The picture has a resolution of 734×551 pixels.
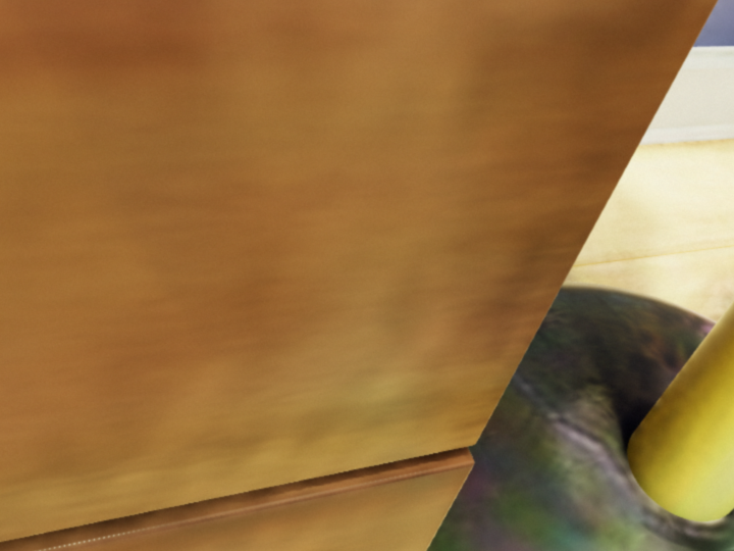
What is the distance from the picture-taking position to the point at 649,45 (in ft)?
0.454

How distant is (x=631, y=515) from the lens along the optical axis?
0.478 m

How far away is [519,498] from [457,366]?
0.320 m

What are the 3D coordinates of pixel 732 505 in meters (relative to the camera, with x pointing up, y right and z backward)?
(-0.118, 0.188, -0.474)

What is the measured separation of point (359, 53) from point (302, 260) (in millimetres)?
39

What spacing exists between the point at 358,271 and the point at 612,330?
18.41 inches

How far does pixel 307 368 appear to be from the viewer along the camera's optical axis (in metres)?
0.171

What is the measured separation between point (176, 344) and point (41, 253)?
0.032 metres

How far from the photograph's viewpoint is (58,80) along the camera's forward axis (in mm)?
108

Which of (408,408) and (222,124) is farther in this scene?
(408,408)

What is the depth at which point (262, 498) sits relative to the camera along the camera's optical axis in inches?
8.01

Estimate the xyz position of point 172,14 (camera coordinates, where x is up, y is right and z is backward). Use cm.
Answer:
(3.0, -2.2, -10.7)

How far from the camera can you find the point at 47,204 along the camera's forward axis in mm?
121

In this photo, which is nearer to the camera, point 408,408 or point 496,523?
point 408,408

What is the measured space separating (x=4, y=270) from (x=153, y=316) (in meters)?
0.025

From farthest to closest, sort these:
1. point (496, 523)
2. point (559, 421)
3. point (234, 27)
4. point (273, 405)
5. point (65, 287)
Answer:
point (559, 421) > point (496, 523) > point (273, 405) > point (65, 287) > point (234, 27)

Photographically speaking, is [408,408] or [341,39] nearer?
[341,39]

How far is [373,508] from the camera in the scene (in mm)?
222

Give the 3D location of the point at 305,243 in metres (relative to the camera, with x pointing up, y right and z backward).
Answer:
(0.005, -0.010, -0.145)

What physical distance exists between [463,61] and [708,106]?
0.769 metres

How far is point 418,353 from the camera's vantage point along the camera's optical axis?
0.180m

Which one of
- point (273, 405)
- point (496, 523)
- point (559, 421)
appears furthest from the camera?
point (559, 421)

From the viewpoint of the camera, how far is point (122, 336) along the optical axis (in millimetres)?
146
